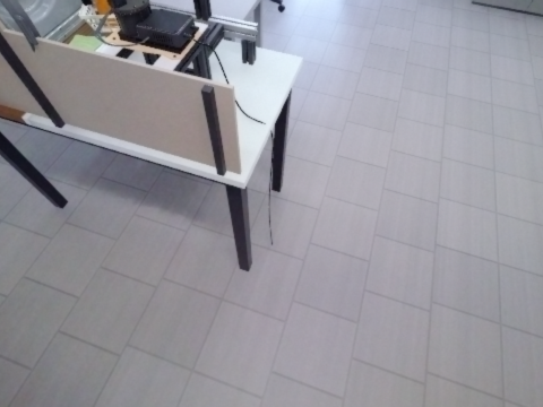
The spot at pixel (x=470, y=250) is less than 0.84 meters from camera, true? Answer yes or no. Answer: no
Does the spot at pixel (x=229, y=236) lie beyond 1.1 meters of the camera? Answer yes or no. Answer: yes
What's the length of the vector from the spot at pixel (x=397, y=364) to the spot at pixel (x=470, y=250), in m? Answer: about 0.71 meters
